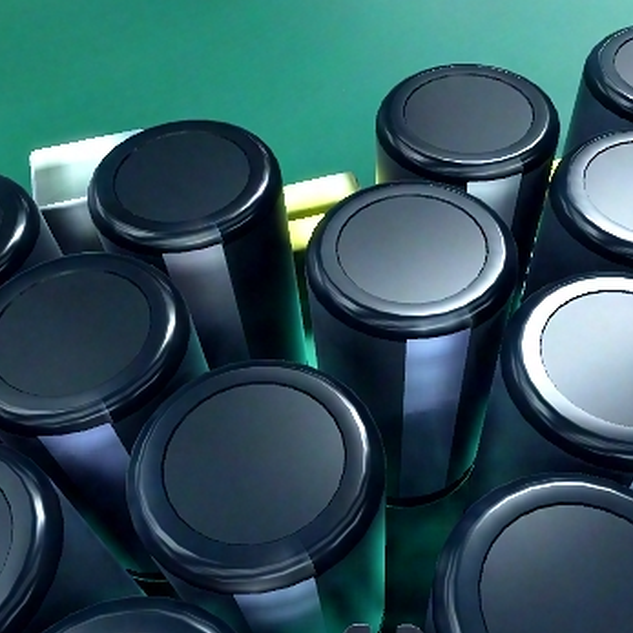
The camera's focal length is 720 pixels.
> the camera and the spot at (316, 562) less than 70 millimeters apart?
no
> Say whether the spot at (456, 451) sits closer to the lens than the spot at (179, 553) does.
no
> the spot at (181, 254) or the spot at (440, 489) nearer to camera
spot at (181, 254)
